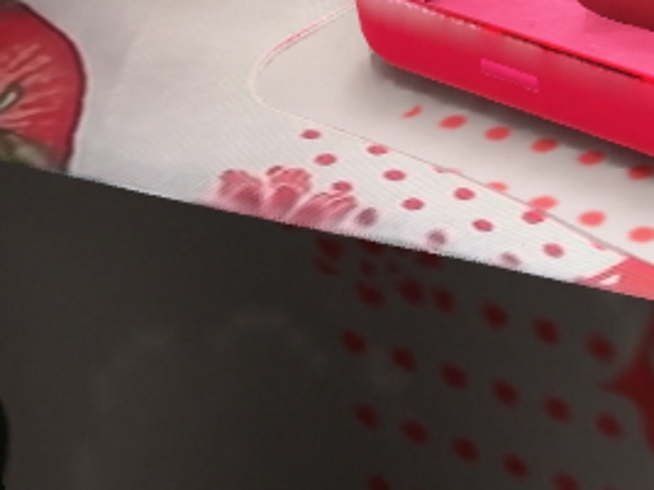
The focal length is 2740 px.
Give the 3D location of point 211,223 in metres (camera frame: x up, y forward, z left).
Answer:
(0.003, 0.334, 0.014)

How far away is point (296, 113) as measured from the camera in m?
0.35

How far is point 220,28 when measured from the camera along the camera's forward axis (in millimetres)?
369

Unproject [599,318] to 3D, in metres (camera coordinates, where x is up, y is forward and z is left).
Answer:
(-0.008, 0.305, -0.030)

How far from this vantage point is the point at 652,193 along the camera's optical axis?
1.038 ft

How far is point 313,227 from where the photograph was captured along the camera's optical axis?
0.32 meters

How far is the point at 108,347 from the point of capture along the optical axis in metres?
0.36

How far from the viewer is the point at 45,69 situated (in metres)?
0.37

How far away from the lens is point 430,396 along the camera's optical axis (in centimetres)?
32.9

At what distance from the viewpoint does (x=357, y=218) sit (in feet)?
1.06

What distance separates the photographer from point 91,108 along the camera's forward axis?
35.7 cm

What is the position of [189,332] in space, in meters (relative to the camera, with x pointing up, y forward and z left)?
(-0.011, 0.348, 0.017)
